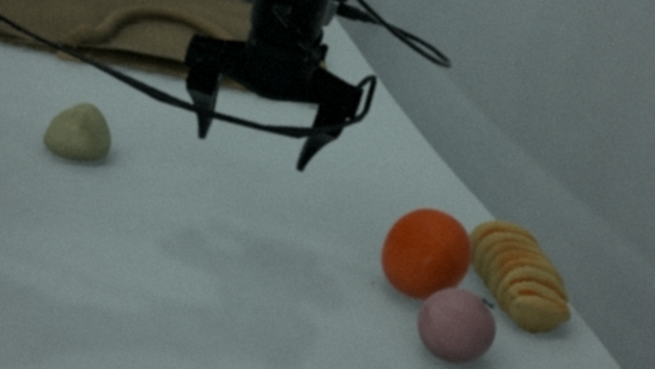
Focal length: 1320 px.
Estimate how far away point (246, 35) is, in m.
1.598
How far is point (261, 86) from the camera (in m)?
1.038
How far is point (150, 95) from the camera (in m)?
0.988
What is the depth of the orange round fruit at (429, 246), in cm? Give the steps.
Physical size ≈ 7.8 cm
Edge pixels: (405, 295), (447, 213)
Size in pixels = √((447 − 405)² + (295 − 213)²) = 92 px
Distance from the camera = focal length × physical size / size in pixels = 1320 × 7.8 / 92 = 111.9 cm
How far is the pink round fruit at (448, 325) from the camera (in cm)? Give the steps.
Physical size ≈ 6.1 cm
Edge pixels: (417, 325), (495, 325)
Size in pixels = 495 − 417 = 78 px
Distance from the camera = focal length × physical size / size in pixels = 1320 × 6.1 / 78 = 103.2 cm
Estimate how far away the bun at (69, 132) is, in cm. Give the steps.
Physical size ≈ 5.8 cm
Edge pixels: (45, 132), (110, 132)
Size in pixels = 110 − 45 = 65 px
Distance from the camera = focal length × physical size / size in pixels = 1320 × 5.8 / 65 = 117.8 cm
